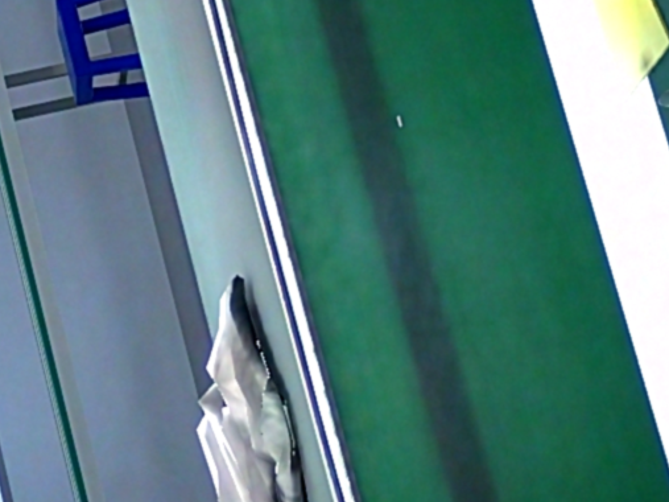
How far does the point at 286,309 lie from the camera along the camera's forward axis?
0.788 metres

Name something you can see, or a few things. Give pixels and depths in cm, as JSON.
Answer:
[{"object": "white cloth", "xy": [244, 407], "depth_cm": 89.0}]

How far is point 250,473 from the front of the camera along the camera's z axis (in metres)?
0.882

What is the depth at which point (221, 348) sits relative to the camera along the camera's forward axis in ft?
2.965

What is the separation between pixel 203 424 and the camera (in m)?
0.945
